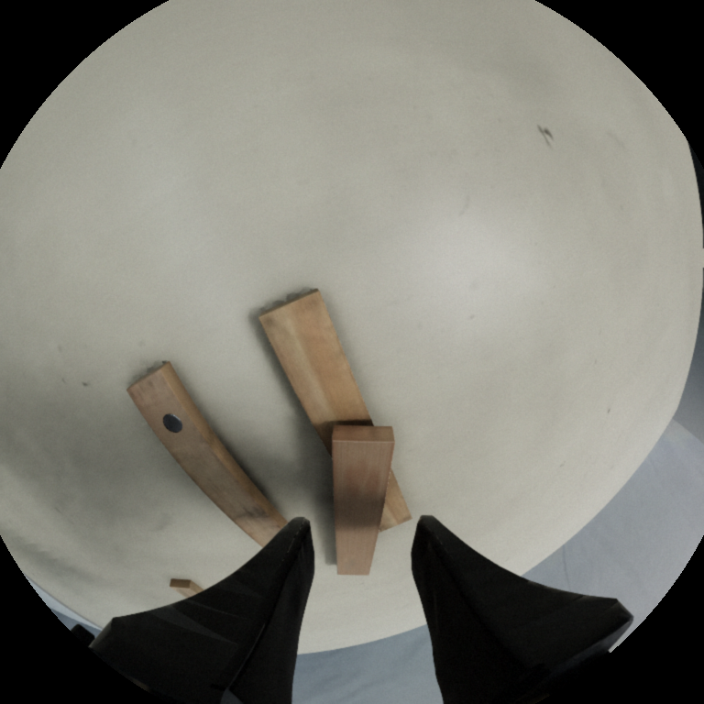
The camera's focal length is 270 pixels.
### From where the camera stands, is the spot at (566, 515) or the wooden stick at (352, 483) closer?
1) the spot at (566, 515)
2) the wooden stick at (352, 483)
2

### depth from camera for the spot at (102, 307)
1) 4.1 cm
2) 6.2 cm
2

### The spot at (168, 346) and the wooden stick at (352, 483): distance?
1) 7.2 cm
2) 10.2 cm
1

